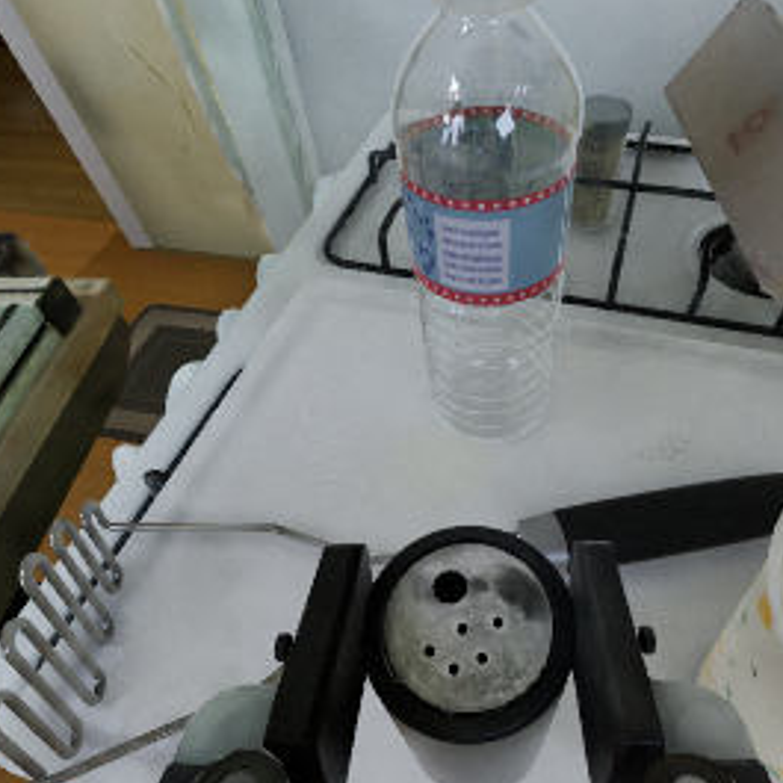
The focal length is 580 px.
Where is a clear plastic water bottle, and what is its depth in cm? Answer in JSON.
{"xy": [447, 128], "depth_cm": 16.8}
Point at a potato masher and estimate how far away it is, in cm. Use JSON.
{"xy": [72, 722], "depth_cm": 20.8}
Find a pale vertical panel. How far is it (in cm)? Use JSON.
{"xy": [237, 78], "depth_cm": 63.8}
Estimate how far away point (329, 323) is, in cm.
35.0
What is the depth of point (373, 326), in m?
0.35
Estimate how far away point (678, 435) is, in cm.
29.6
